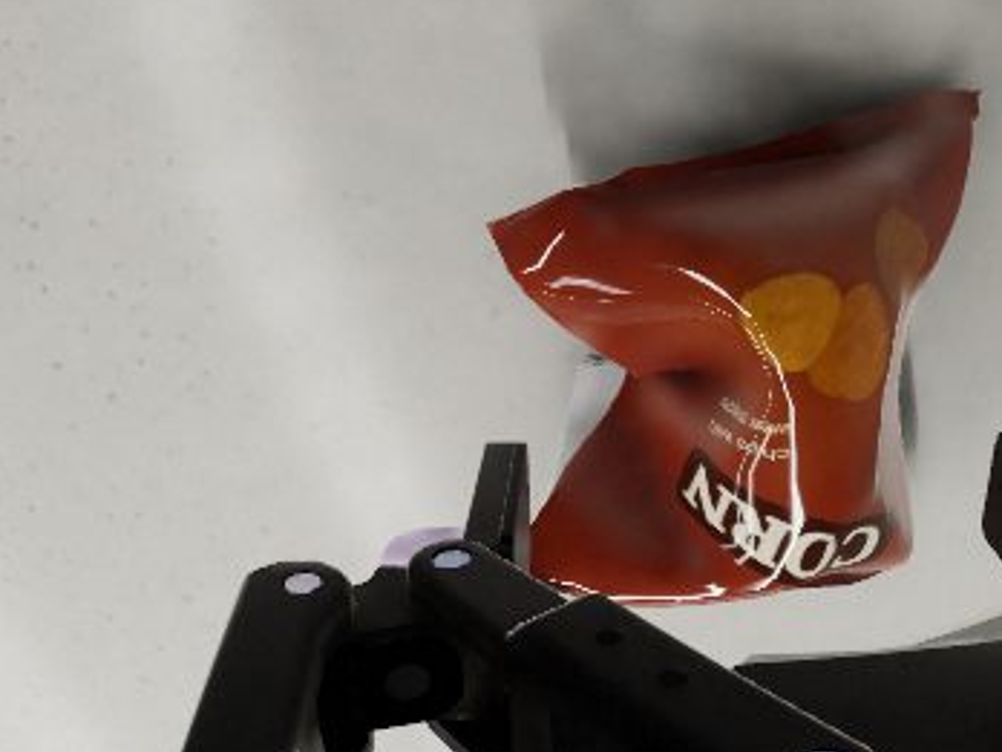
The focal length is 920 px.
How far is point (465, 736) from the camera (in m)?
0.112
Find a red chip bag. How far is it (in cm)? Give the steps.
Pixel: (718, 370)
Endpoints: (732, 150), (787, 590)
Span in pixels = sqrt((787 - 732)^2 + (590 - 150)^2) = 443 px
Real span: about 10.7 cm
Distance = focal length * real span / span in pixels = 920 * 10.7 / 443 = 22.2 cm
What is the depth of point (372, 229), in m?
0.245
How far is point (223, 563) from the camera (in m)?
0.289
